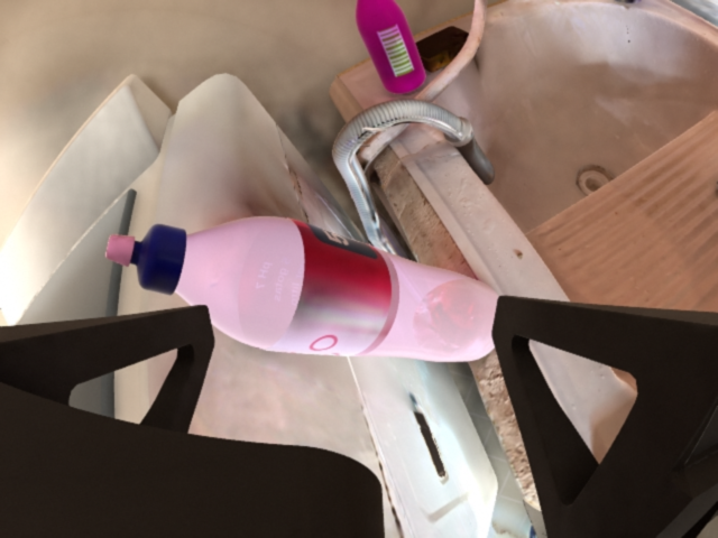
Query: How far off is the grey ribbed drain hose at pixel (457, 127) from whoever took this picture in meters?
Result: 0.331 m
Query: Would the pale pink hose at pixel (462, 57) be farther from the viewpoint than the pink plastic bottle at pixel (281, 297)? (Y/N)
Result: Y
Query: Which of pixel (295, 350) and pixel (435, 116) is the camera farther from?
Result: pixel (435, 116)
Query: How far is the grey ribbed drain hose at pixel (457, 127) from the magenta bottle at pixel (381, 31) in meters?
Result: 0.160 m
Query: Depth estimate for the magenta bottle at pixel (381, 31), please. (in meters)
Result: 0.354 m
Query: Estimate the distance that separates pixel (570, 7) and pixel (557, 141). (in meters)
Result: 0.265 m
